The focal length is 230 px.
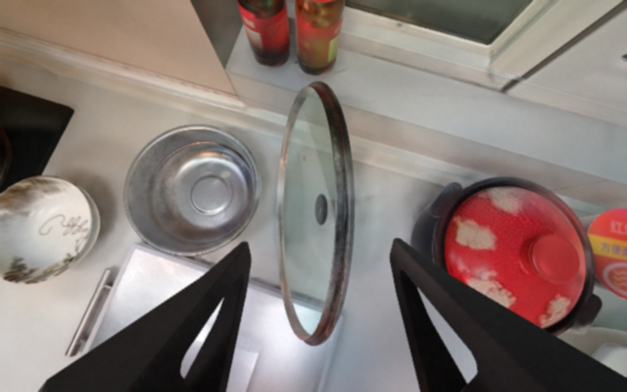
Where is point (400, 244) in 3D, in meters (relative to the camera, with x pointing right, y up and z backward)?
(0.039, -0.022, -0.107)

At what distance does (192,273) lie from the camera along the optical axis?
0.424 m

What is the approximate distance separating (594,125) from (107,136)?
2.862 ft

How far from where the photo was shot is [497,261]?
0.318m

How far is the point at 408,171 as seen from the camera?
0.486 m

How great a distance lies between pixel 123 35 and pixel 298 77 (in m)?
0.268

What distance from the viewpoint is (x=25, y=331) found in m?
0.419

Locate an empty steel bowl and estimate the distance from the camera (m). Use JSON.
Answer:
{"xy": [168, 208], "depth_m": 0.456}

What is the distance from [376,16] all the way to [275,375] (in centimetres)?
58.9

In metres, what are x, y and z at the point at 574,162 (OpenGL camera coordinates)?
(0.396, 0.051, -0.355)

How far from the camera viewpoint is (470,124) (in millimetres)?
361

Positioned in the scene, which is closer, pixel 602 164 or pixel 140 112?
pixel 602 164

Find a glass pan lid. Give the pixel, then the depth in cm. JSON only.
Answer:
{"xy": [313, 128], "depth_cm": 32.7}

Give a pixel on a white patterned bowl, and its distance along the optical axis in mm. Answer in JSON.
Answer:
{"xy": [33, 211], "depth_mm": 433}

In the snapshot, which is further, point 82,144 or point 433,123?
point 82,144

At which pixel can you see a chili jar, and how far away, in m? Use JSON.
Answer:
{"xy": [314, 25], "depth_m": 0.274}

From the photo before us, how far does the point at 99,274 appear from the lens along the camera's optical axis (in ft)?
1.440

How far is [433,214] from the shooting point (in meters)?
0.358

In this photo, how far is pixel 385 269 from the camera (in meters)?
0.455

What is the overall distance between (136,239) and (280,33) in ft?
1.457

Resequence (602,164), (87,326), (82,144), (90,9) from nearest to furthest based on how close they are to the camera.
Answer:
(90,9), (602,164), (87,326), (82,144)

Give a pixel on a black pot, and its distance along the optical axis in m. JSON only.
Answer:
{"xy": [426, 244], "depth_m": 0.381}
